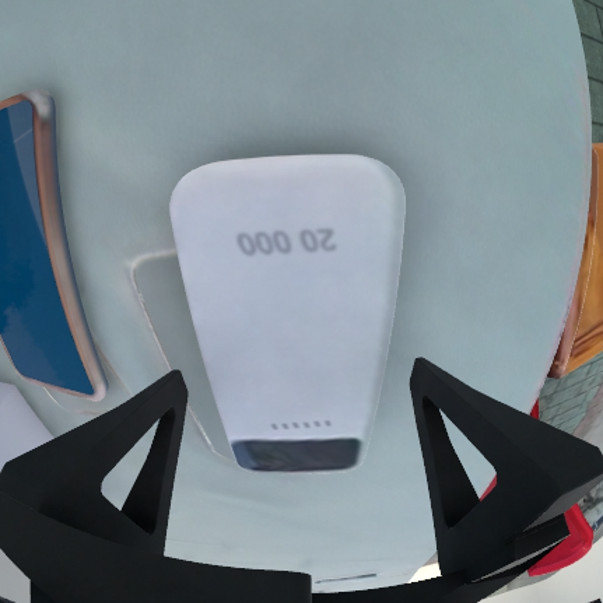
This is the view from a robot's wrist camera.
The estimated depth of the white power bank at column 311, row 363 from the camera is 11 cm.
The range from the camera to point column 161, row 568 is 3 cm.
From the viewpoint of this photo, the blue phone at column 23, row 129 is 7 cm away.
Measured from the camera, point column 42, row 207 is 9 cm away.
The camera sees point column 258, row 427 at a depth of 13 cm.
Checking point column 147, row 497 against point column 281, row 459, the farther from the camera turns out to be point column 281, row 459.
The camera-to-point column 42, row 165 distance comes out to 8 cm.
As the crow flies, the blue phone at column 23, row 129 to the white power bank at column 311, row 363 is 15 cm.
